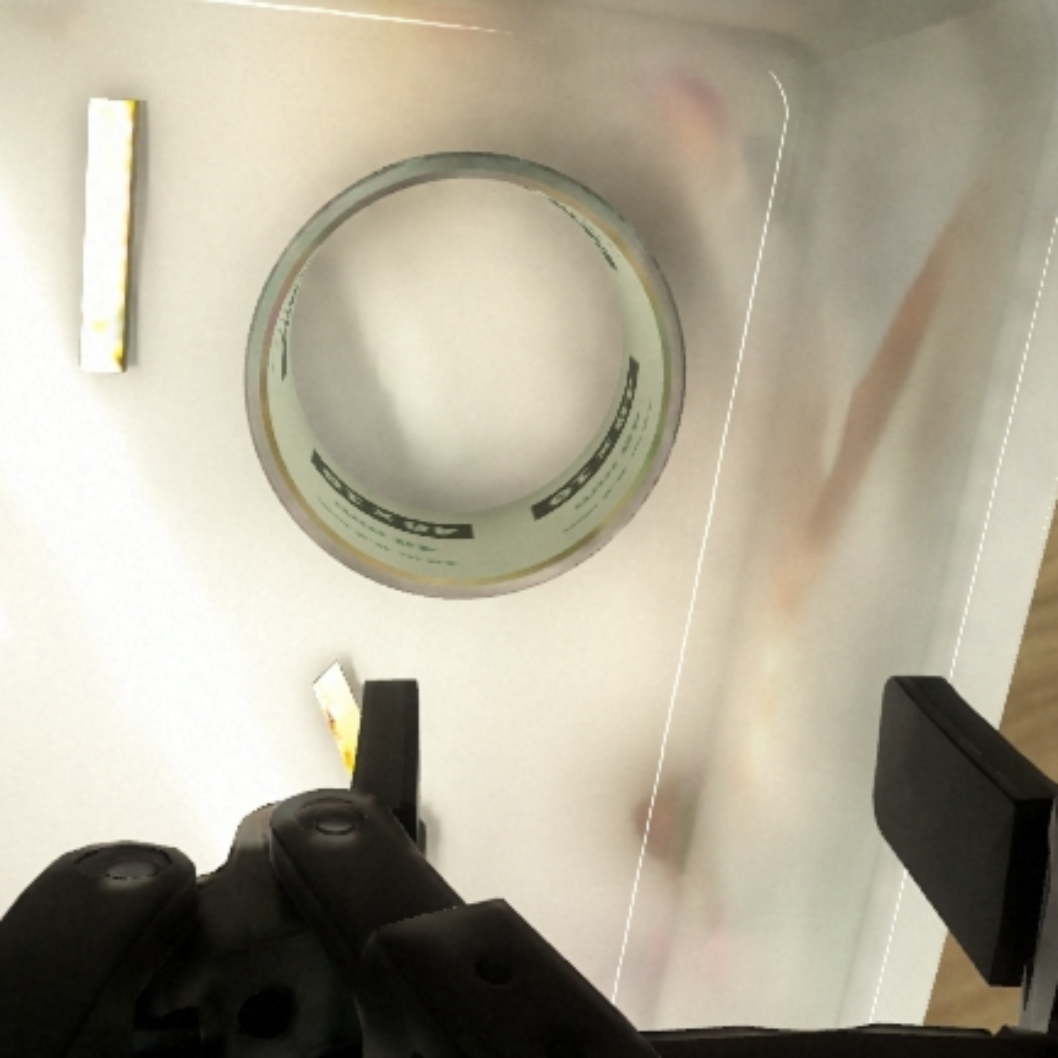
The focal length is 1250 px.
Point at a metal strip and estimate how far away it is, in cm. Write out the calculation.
Location: (106, 302)
Edges: (104, 371), (114, 98)
Size in pixels = √((114 − 104)² + (371 − 98)²) = 273 px
Real size ≈ 5.6 cm
Distance = focal length × real size / size in pixels = 1250 × 5.6 / 273 = 25.6 cm
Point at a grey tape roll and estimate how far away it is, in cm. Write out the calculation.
Location: (554, 544)
Edges: (465, 151), (465, 600)
Size in pixels = 600 − 151 = 449 px
Real size ≈ 8.4 cm
Distance = focal length × real size / size in pixels = 1250 × 8.4 / 449 = 23.4 cm
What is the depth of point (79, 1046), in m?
0.090
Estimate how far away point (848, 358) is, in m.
0.244
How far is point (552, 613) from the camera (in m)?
0.299
